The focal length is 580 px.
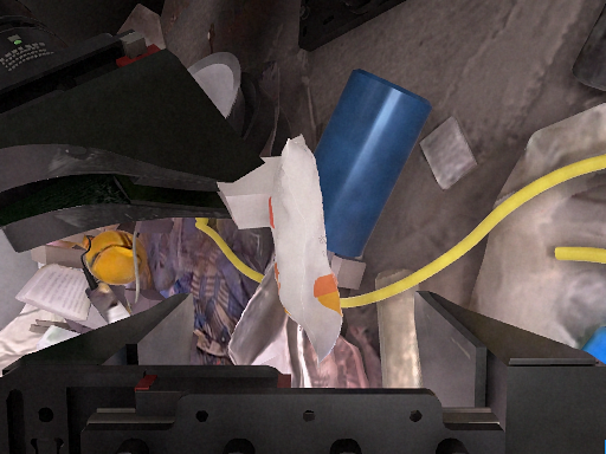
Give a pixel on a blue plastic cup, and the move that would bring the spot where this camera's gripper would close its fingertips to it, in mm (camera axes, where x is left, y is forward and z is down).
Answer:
[355, 129], offset (-35, 193, -103)

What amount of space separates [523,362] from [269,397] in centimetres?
5.8

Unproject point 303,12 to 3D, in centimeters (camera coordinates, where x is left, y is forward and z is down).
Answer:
(-0.1, 55.5, -20.6)

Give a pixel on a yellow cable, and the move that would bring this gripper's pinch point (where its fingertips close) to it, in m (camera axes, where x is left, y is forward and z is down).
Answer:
[487, 224], offset (-0.101, 0.117, -0.037)

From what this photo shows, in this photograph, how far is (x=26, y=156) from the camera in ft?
0.77

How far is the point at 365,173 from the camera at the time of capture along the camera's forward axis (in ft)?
1.32

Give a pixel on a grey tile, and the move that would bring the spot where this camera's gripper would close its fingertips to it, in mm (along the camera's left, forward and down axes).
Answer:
(447, 163), offset (-100, 198, -80)

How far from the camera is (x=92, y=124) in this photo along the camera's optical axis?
0.24m

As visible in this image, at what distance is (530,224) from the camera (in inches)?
12.38

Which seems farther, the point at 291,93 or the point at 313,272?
the point at 291,93

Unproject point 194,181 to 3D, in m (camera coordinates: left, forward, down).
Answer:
(0.046, 0.244, -0.019)

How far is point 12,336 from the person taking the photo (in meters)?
0.82

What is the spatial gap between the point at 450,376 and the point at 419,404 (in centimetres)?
5.5

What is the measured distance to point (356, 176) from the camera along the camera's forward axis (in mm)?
403

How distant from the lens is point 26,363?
12.9cm

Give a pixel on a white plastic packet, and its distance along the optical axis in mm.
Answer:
(304,276), 226 mm

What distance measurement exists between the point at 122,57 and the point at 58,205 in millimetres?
74

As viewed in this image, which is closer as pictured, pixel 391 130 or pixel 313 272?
pixel 313 272

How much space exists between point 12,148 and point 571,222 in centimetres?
26.6

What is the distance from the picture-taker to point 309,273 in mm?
229
